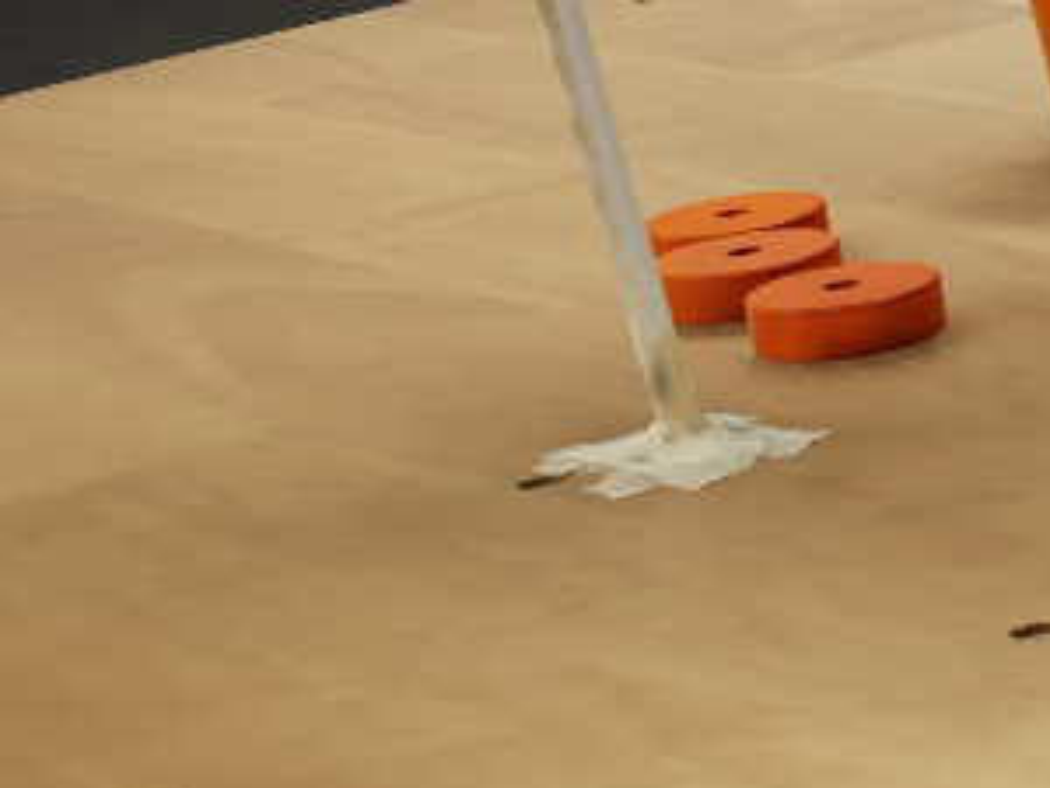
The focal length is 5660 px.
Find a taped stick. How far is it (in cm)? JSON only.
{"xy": [677, 436], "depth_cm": 97.4}
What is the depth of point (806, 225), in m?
1.11
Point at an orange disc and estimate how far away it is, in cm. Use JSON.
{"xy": [915, 309], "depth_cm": 103.0}
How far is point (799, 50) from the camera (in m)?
1.36
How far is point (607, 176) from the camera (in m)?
0.96
